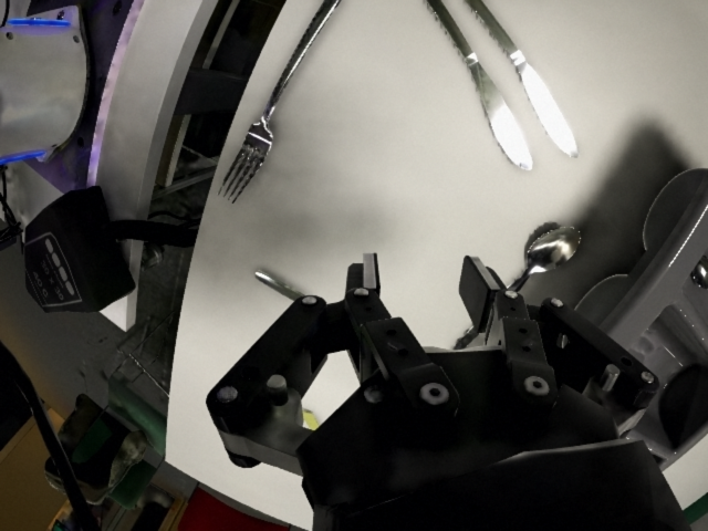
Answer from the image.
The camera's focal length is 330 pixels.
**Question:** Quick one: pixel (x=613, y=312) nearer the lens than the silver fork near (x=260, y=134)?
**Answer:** Yes

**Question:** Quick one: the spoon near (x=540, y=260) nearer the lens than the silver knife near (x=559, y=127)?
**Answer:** No

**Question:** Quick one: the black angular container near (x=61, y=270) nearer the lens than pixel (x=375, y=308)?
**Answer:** No

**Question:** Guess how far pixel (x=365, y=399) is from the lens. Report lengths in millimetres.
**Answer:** Roughly 78 millimetres

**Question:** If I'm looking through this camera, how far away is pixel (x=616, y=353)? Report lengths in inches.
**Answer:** Roughly 3.3 inches

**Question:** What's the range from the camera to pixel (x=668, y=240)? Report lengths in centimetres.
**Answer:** Roughly 15.8 centimetres

